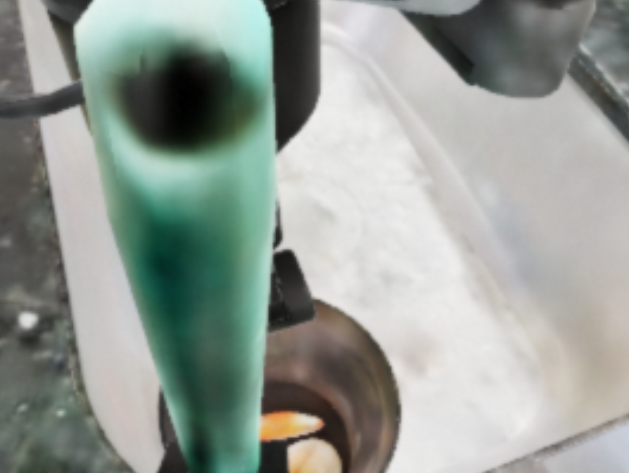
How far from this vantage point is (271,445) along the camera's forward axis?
0.151m

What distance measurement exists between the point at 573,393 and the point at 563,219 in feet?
0.350

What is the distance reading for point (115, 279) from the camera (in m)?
0.433

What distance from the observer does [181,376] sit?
0.093 m

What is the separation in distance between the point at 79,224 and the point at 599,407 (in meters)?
0.314

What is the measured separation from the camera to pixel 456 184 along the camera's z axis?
513mm

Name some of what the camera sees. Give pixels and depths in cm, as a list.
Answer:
- green squeegee [210, 210]: 6.5 cm

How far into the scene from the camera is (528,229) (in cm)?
45.8

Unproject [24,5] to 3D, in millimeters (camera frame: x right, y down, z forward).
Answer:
(-193, -154, 420)

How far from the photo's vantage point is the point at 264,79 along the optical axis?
6.0cm

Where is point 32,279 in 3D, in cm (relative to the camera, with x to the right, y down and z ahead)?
(-12.3, 1.8, 27.7)

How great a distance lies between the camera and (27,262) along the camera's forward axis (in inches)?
11.08

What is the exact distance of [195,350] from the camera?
86 mm
